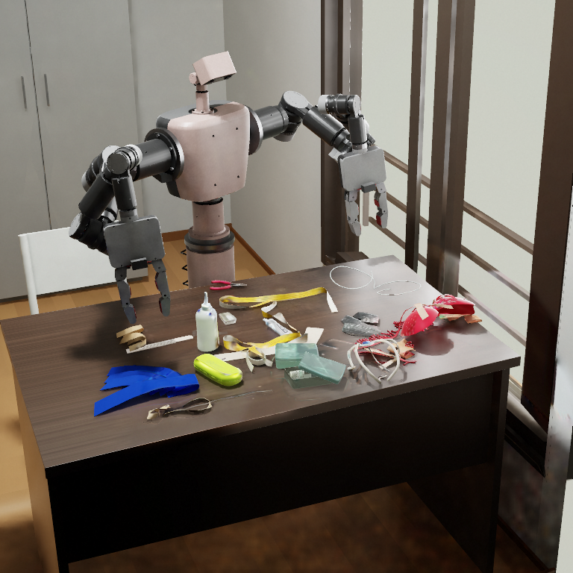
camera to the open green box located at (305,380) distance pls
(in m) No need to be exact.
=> Maybe 2.8 m.
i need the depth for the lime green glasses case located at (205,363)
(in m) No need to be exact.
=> Estimated at 2.8 m.
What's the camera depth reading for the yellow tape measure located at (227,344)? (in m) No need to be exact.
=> 3.0 m from the camera.
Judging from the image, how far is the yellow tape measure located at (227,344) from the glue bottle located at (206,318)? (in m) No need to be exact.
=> I'd say 0.1 m.
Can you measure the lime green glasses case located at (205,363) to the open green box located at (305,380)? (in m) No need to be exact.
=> Estimated: 0.3 m.
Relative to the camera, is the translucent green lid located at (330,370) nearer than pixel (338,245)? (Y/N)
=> Y
